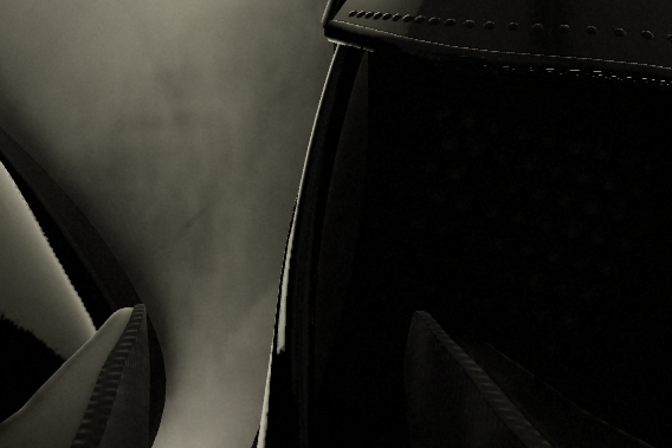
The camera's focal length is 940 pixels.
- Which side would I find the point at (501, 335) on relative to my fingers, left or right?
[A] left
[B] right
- B
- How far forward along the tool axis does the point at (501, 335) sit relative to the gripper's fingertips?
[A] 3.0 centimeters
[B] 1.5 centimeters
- A
